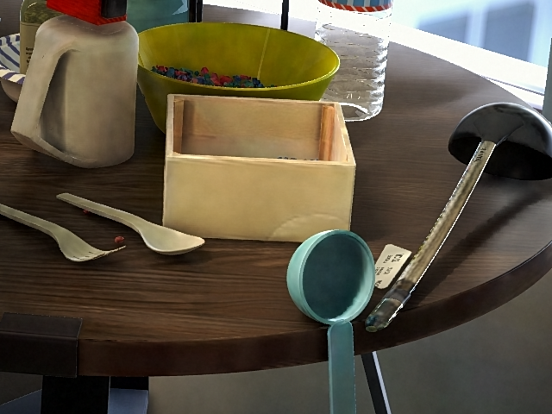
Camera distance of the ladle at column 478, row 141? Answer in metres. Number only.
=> 1.332
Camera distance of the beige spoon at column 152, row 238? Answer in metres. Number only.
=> 1.163
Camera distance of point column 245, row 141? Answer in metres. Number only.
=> 1.290
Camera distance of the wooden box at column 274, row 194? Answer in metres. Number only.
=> 1.171
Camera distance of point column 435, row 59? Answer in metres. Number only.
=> 1.612
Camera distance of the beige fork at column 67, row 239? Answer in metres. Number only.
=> 1.148
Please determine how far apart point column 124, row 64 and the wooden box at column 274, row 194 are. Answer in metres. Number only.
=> 0.182
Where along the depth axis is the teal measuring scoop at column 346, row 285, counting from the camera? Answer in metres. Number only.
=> 1.093
